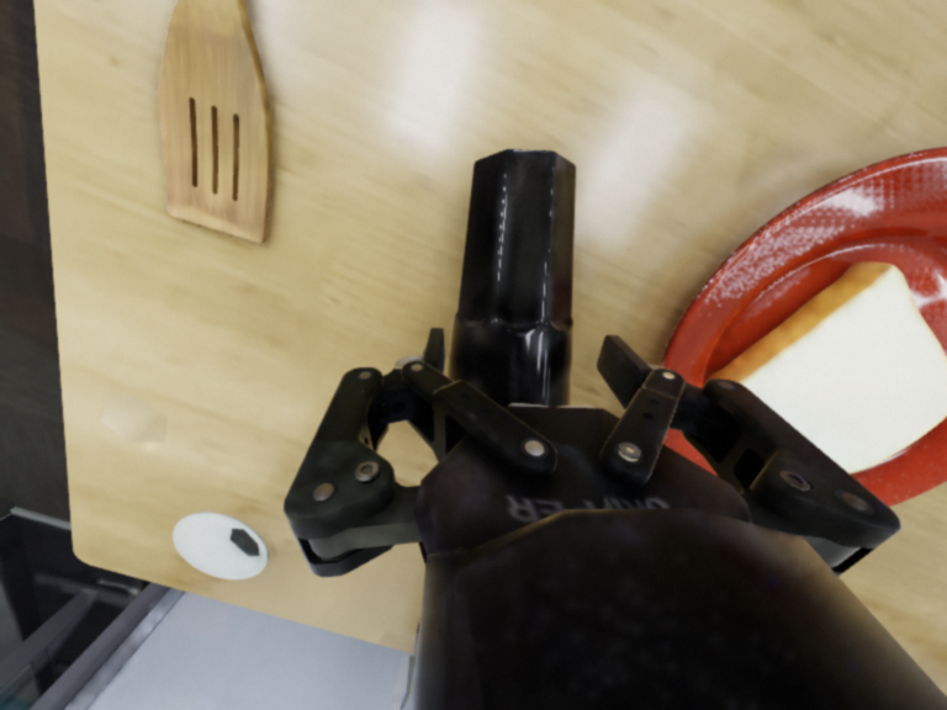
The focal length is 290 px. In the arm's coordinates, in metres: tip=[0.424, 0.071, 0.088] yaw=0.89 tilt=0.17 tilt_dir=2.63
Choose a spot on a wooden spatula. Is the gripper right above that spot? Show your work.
Wooden spatula: pixel (220, 150)
Going straight down, the gripper lands at: (513, 321)
Offset right in the image ≈ -0.178 m
Offset up in the image ≈ 0.093 m
Image right, in the arm's axes = (cos(yaw), sin(yaw)) = (cos(0.89), sin(0.89)) = (0.629, 0.777)
Image up, in the arm's axes = (-sin(yaw), cos(yaw)) = (-0.777, 0.629)
Move = offset right × image right + offset up × image up = -0.178 × (0.629, 0.777) + 0.093 × (-0.777, 0.629) = (-0.184, -0.080) m
New position = tip + move = (0.424, 0.071) + (-0.184, -0.080) = (0.240, -0.009) m
Distance to move = √((-0.184)² + (-0.080)²) = 0.201 m
Lined up (within 0.02 m)? 0.201 ≥ 0.02, so no
